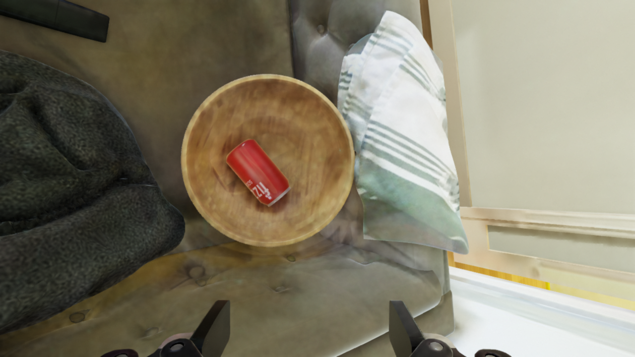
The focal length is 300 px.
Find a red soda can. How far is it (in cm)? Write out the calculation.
Position in the image: (252, 174)
Opposite edges: (236, 146), (280, 198)
Size in pixels = sqrt((280 - 236)^2 + (198 - 146)^2) = 68 px
Physical size ≈ 11.9 cm
Distance from the camera = focal length * physical size / size in pixels = 300 * 11.9 / 68 = 52.5 cm
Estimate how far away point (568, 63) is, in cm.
116.6
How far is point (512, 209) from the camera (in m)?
1.381
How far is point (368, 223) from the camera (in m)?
0.496
